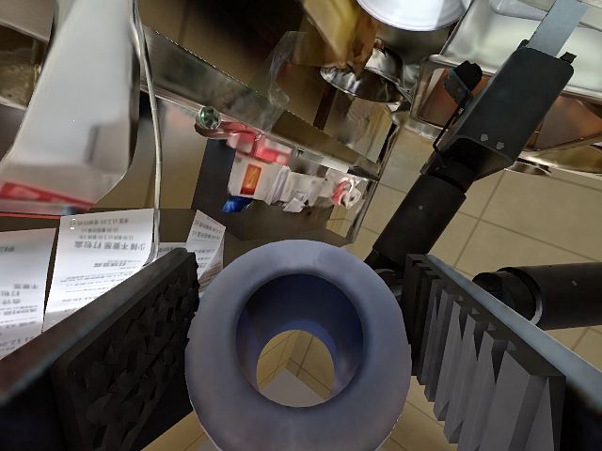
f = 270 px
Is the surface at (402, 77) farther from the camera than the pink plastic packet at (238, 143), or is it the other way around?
The surface at (402, 77)
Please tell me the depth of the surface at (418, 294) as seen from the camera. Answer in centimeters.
6.1 centimeters
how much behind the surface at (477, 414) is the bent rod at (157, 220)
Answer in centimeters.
17.8 centimeters
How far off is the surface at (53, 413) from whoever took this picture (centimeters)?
3.2 centimeters
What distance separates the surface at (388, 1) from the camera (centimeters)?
38.9 centimeters
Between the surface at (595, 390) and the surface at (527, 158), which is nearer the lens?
The surface at (595, 390)
